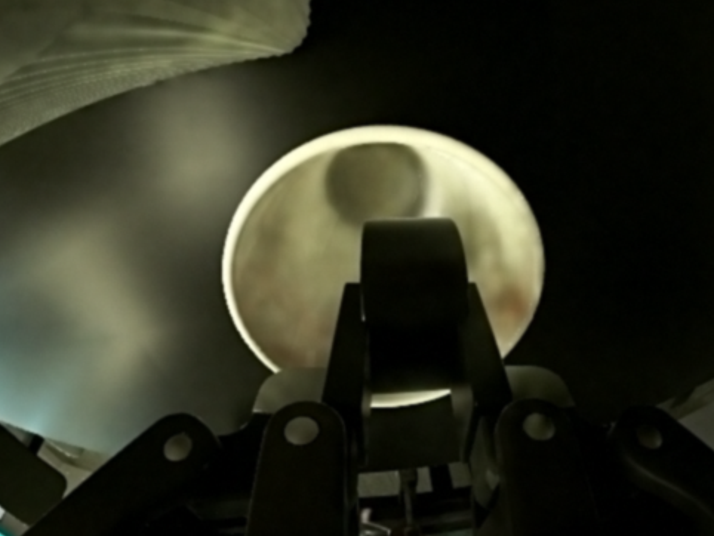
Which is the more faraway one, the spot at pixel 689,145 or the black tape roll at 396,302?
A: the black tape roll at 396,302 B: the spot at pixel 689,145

B

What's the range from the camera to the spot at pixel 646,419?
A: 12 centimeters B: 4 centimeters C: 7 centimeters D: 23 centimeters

B

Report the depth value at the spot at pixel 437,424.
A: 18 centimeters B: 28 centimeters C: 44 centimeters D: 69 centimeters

B

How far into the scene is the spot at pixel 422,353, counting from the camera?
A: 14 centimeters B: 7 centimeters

B

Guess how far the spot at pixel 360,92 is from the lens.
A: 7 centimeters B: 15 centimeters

B

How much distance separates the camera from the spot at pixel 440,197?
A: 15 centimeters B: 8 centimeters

A

